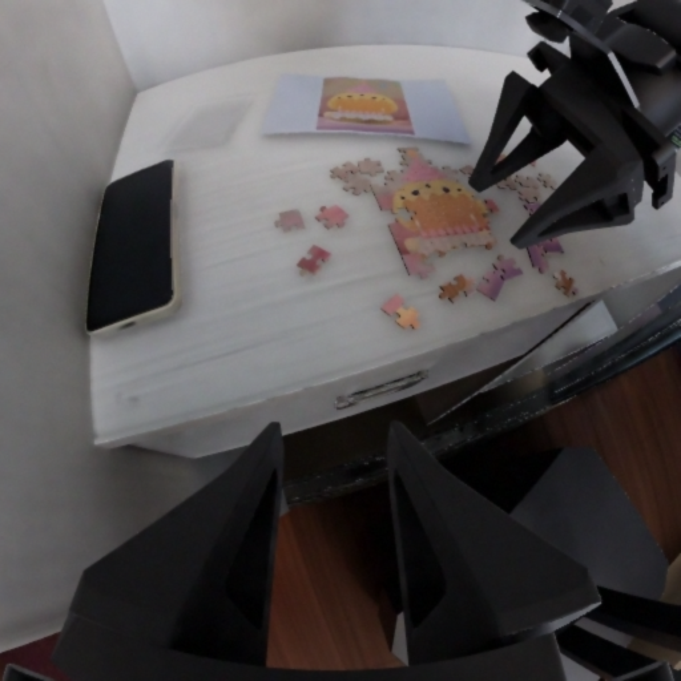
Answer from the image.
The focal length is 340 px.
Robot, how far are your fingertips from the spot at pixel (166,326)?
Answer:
approx 15.6 centimetres
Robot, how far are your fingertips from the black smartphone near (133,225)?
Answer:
approx 23.6 centimetres
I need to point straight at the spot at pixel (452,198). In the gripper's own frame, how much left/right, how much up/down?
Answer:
9.6 centimetres to the right / 5.6 centimetres up
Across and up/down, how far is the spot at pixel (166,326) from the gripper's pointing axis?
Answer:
11.2 centimetres to the left / 1.4 centimetres down
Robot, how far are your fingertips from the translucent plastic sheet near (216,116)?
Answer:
approx 36.6 centimetres
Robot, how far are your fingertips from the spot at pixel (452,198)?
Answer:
approx 22.5 centimetres
